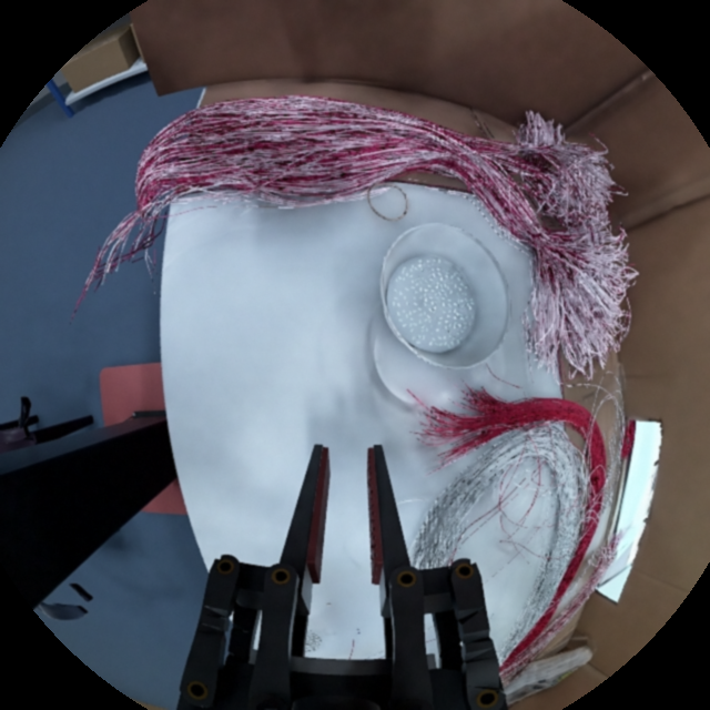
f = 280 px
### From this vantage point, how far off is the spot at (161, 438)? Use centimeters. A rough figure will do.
53 cm

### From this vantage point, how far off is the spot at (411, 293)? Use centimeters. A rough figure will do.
24 cm

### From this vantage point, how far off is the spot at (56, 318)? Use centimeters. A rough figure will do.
62 cm

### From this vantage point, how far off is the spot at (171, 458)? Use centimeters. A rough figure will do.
56 cm

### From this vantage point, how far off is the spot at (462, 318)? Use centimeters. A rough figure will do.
25 cm

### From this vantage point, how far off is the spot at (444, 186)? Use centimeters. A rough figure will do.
27 cm

